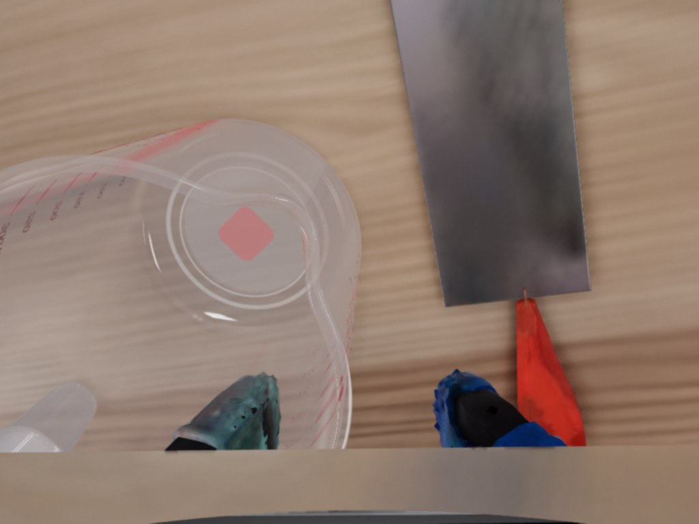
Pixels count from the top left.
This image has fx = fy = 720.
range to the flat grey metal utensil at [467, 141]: 200 mm
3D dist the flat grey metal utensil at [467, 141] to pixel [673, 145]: 55 mm
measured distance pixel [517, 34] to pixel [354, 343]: 108 mm
